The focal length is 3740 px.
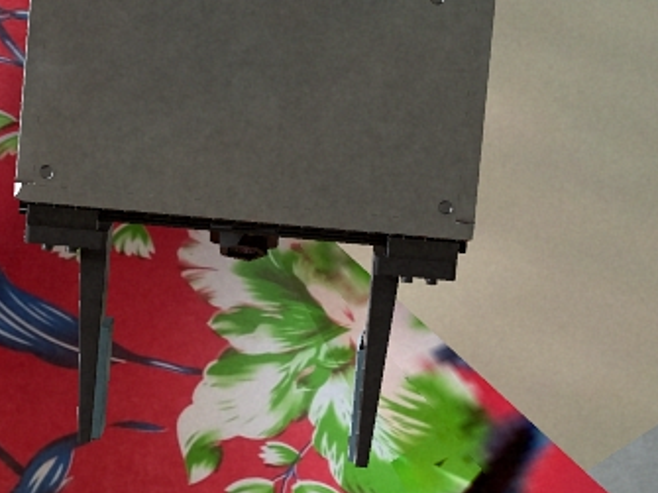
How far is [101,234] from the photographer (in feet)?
4.046

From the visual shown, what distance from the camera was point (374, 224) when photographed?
4.035 feet

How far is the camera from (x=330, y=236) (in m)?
1.239

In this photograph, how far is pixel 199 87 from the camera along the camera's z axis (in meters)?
1.225

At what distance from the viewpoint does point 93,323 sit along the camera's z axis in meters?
1.240

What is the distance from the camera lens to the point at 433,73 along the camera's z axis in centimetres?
122.5

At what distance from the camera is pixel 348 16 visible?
1223 millimetres

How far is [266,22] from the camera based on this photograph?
48.15 inches

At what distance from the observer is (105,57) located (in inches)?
48.20

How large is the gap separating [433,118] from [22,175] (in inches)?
5.36

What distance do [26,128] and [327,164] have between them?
99mm

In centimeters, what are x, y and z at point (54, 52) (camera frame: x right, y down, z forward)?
(-9.0, -6.4, 122.4)

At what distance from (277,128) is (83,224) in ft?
0.236

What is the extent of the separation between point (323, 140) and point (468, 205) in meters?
0.052

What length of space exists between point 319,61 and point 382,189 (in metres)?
0.047

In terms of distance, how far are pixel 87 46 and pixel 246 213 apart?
0.076 m

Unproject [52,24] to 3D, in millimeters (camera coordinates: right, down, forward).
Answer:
(-91, -73, 1223)

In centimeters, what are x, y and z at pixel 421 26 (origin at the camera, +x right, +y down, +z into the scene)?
(3.0, -7.2, 122.3)
